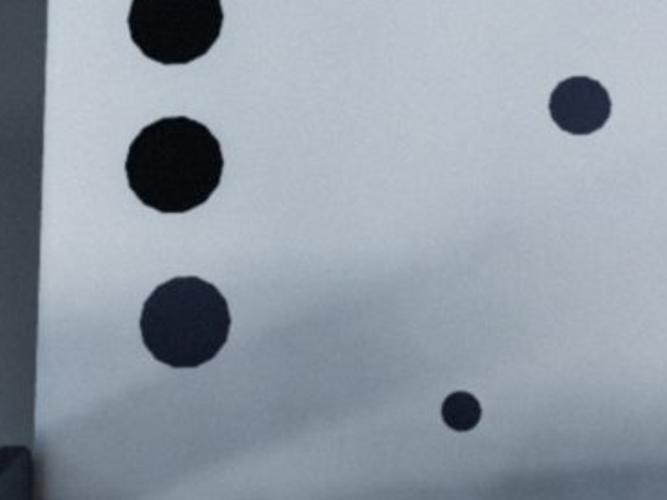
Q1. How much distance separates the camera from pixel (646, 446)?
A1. 4.2 in.

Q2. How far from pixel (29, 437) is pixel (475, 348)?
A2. 4.8 in.

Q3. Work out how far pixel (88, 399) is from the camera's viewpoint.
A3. 4.4 in.

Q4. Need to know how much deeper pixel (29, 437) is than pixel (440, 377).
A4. 3.7 in.

